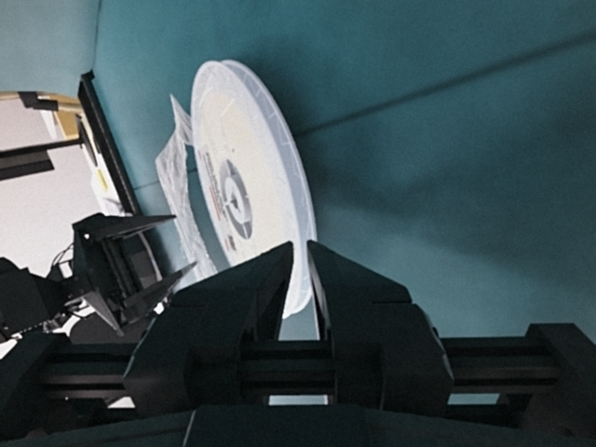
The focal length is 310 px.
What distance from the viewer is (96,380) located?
0.262ft

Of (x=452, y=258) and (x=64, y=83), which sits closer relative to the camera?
(x=452, y=258)

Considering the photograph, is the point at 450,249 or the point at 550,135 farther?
the point at 450,249

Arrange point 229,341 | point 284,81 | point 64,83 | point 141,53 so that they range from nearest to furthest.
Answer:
point 229,341
point 284,81
point 141,53
point 64,83

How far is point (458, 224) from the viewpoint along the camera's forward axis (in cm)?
12.7

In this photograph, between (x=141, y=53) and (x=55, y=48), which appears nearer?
(x=141, y=53)

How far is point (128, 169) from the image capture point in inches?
24.57

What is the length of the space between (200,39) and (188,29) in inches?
0.80

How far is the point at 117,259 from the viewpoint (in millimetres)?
386

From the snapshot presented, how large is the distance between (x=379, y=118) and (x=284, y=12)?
3.10 inches

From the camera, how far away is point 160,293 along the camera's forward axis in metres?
0.387

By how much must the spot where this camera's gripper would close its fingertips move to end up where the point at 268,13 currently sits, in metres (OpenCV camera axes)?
(-0.016, -0.128, 0.008)

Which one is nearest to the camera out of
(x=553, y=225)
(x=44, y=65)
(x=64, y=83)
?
(x=553, y=225)

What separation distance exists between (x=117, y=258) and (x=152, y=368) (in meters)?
0.367

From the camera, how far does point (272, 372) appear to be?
0.077 m

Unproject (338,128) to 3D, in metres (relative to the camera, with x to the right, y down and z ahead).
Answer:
(0.021, -0.048, 0.159)

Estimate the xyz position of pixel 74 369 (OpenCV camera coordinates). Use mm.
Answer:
(-57, 37, 80)

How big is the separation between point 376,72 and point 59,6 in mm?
469

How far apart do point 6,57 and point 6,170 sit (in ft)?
1.651

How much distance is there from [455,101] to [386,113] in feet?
0.098

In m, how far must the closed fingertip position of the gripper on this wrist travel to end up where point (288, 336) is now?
0.168

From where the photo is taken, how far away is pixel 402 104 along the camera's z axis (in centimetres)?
12.8

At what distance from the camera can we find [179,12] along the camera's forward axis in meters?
0.248

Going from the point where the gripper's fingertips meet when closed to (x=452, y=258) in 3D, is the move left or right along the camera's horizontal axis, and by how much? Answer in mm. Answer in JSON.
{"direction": "right", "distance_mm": 66}

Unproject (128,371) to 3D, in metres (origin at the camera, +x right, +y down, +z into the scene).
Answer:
(-0.040, 0.035, 0.074)

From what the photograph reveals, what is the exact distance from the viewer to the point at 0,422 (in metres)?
0.071

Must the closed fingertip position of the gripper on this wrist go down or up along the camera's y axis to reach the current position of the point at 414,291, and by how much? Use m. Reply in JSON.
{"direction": "down", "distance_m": 0.020}
